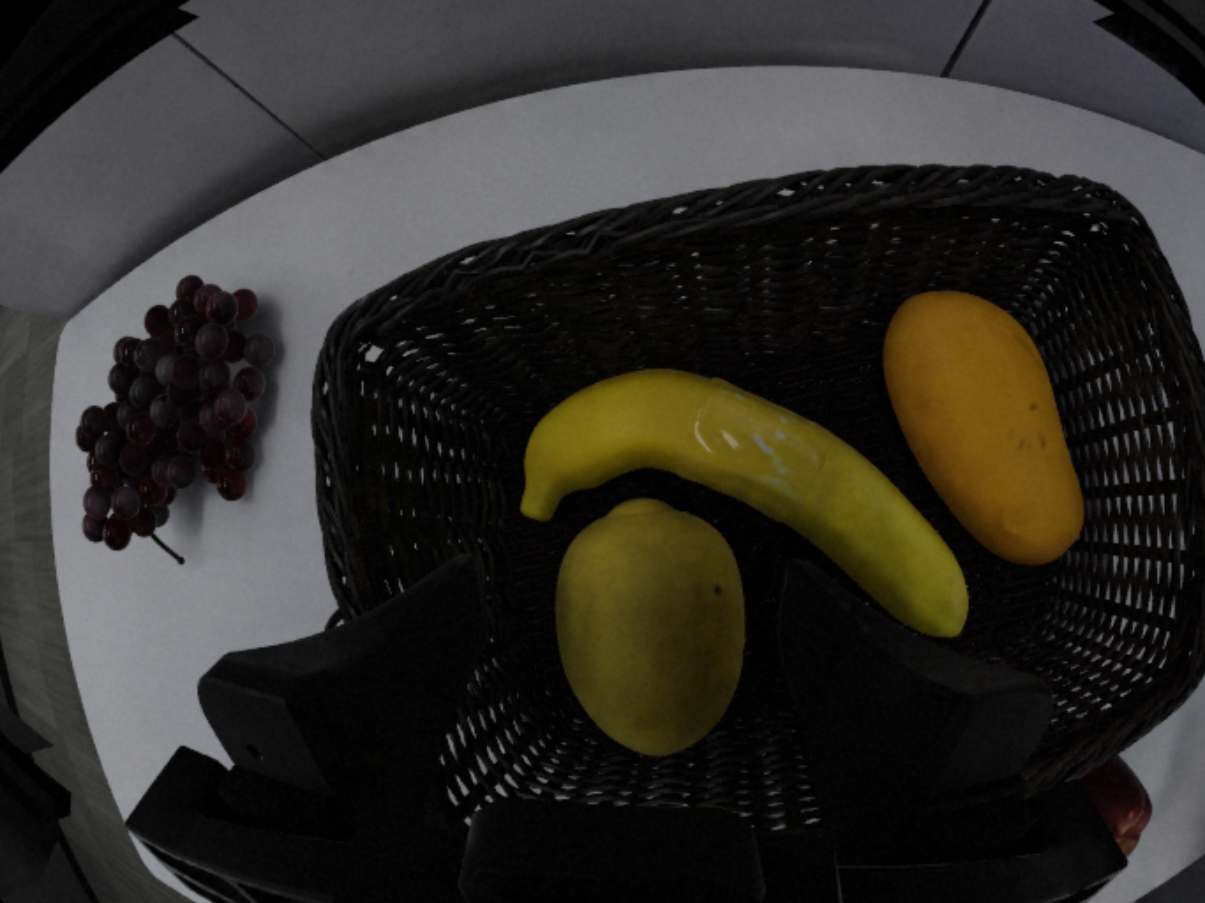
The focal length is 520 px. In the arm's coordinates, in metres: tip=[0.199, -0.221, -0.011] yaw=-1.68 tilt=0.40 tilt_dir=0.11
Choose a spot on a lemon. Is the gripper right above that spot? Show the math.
Lemon: pixel (651, 600)
Where the gripper would land: (640, 574)
Error right in the image ~ 0.003 m
Error up in the image ~ -0.007 m
Image right, in the arm's axes = (cos(yaw), sin(yaw)) = (cos(-1.68), sin(-1.68)) = (-0.109, -0.994)
Image up, in the arm's axes = (-sin(yaw), cos(yaw)) = (0.994, -0.109)
Move = error right * image right + error up * image up = 0.003 * (-0.109, -0.994) + (-0.007) * (0.994, -0.109) = (-0.007, -0.002) m
New position = tip + move = (0.199, -0.221) + (-0.007, -0.002) = (0.192, -0.223) m
Length of the move = sqrt((-0.007)**2 + (-0.002)**2) = 0.007 m
Lined up (within 0.02 m)? 0.007 < 0.02, so yes
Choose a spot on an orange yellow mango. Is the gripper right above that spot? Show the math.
Orange yellow mango: pixel (1018, 501)
Where the gripper would land: (640, 574)
Error right in the image ~ 0.130 m
Error up in the image ~ 0.022 m
Image right, in the arm's axes = (cos(yaw), sin(yaw)) = (cos(-1.68), sin(-1.68)) = (-0.109, -0.994)
Image up, in the arm's axes = (-sin(yaw), cos(yaw)) = (0.994, -0.109)
Move = error right * image right + error up * image up = 0.130 * (-0.109, -0.994) + 0.022 * (0.994, -0.109) = (0.008, -0.132) m
New position = tip + move = (0.199, -0.221) + (0.008, -0.132) = (0.207, -0.353) m
Length of the move = sqrt(0.008**2 + (-0.132)**2) = 0.132 m
Lined up (within 0.02 m)? 0.132 >= 0.02, so no
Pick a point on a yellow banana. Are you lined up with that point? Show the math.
Yellow banana: pixel (863, 538)
Where the gripper would land: (640, 574)
Error right in the image ~ 0.070 m
Error up in the image ~ 0.010 m
Image right, in the arm's axes = (cos(yaw), sin(yaw)) = (cos(-1.68), sin(-1.68)) = (-0.109, -0.994)
Image up, in the arm's axes = (-sin(yaw), cos(yaw)) = (0.994, -0.109)
Move = error right * image right + error up * image up = 0.070 * (-0.109, -0.994) + 0.010 * (0.994, -0.109) = (0.002, -0.071) m
New position = tip + move = (0.199, -0.221) + (0.002, -0.071) = (0.201, -0.292) m
Length of the move = sqrt(0.002**2 + (-0.071)**2) = 0.071 m
Lined up (within 0.02 m)? 0.071 >= 0.02, so no
